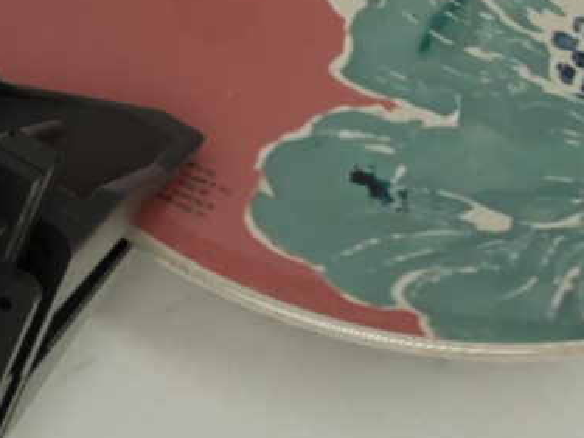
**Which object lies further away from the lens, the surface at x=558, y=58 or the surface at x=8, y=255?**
the surface at x=558, y=58

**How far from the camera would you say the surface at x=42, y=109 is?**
The surface at x=42, y=109 sits about 0.300 m away.

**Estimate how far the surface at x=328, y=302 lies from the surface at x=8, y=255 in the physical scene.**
About 0.078 m, straight-line.

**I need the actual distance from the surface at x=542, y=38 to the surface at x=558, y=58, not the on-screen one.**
roughly 0.007 m

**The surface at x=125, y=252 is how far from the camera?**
0.300 m, roughly.

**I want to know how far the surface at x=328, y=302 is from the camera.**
Close to 0.292 m.

